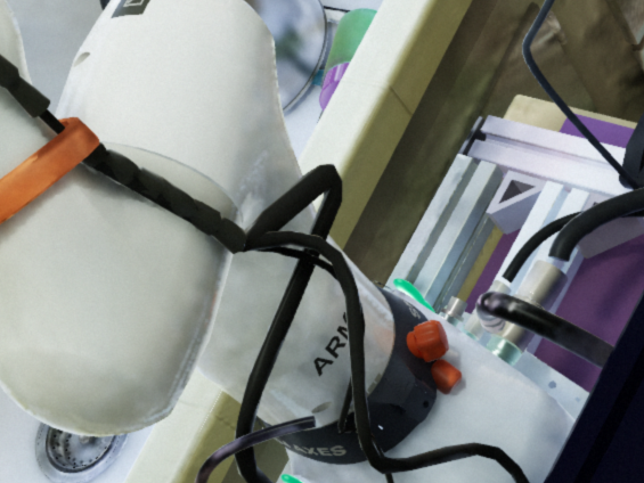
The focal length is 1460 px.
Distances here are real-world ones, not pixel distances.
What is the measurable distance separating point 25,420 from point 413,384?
2.441ft

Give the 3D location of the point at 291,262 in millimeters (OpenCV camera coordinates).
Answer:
(-17, 12, 817)

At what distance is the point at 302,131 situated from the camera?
1.52m

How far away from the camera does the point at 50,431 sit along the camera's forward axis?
150.3 centimetres

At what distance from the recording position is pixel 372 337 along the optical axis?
86.8 centimetres

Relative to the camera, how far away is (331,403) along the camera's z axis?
86.8 cm

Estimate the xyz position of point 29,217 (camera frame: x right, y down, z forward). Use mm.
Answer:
(-134, -11, 679)

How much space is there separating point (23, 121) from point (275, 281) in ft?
0.65

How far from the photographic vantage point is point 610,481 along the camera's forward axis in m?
0.79

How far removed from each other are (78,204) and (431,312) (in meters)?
0.34

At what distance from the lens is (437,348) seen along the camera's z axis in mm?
891

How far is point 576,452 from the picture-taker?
801 mm

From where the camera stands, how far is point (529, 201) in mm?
1084

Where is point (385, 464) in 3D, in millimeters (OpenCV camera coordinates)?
(34, 118, 770)

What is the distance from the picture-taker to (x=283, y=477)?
3.102 feet
